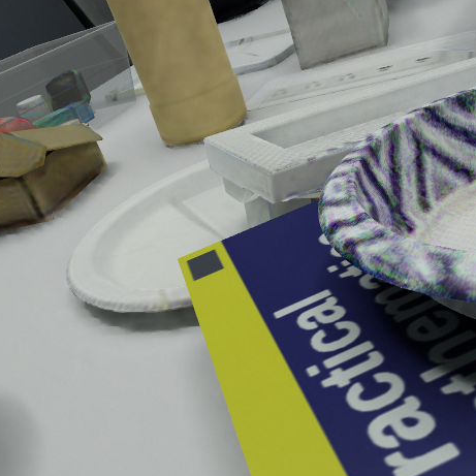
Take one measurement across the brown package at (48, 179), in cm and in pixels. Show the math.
Real size: about 8.3 cm
Endpoints: (43, 128), (53, 216)
Size in pixels = sqrt((53 - 43)^2 + (216 - 128)^2) = 89 px
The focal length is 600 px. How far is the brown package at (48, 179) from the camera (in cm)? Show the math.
Distance = focal length * real size / size in pixels = 600 * 8.3 / 89 = 56.0 cm
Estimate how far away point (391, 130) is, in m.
0.22
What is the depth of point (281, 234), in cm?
26.1
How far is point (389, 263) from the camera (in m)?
0.15
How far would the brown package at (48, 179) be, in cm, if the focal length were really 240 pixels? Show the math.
Distance = focal length * real size / size in pixels = 240 * 8.3 / 89 = 22.4 cm
